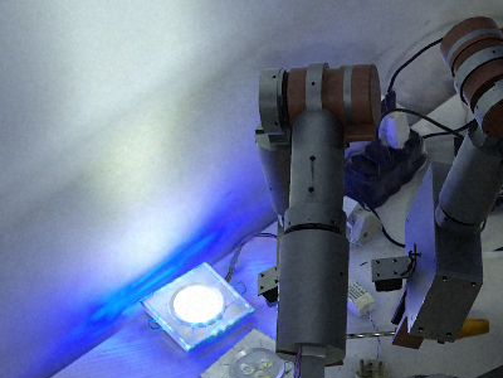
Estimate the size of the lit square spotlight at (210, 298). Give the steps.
Actual size ≈ 10.0 cm
Edge pixels: (159, 330), (240, 281)
Size in pixels = √((240 - 159)² + (330 - 281)²) = 95 px
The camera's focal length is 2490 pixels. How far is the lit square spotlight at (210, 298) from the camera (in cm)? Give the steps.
Depth = focal length · actual size / size in pixels = 2490 · 10.0 / 95 = 262.1 cm
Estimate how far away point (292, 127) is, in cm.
211.3
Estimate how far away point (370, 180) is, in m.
2.581
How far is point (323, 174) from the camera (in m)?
2.075
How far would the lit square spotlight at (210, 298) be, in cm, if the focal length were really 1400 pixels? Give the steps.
Depth = focal length · actual size / size in pixels = 1400 · 10.0 / 95 = 147.4 cm
